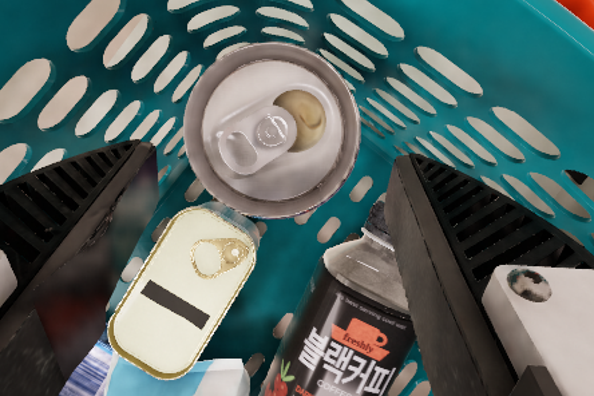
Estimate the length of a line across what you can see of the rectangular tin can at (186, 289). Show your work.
True size ≈ 5.6 cm
Opposite edges: (144, 263), (225, 313)
Size in pixels = √((225 - 144)² + (313 - 263)²) = 95 px
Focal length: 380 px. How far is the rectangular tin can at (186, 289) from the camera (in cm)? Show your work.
Depth = focal length × true size / size in pixels = 380 × 5.6 / 95 = 22.4 cm
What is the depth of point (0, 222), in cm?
8.7
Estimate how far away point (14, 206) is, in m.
0.096
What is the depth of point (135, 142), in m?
0.121
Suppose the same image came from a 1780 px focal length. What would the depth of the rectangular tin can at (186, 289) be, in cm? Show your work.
Depth = focal length × true size / size in pixels = 1780 × 5.6 / 95 = 104.9 cm
